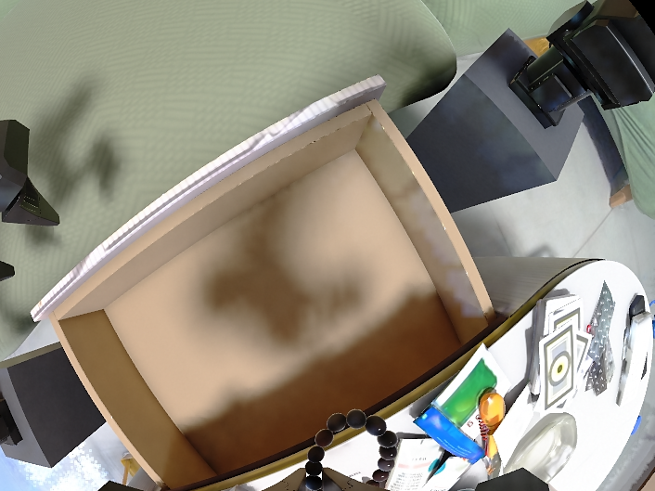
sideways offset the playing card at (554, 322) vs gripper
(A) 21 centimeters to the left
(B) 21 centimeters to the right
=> (B) 21 centimeters to the right
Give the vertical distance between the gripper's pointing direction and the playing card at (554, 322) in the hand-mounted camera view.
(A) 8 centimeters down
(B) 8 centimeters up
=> (B) 8 centimeters up
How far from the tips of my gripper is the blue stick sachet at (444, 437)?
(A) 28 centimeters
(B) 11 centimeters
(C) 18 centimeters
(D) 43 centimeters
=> (B) 11 centimeters
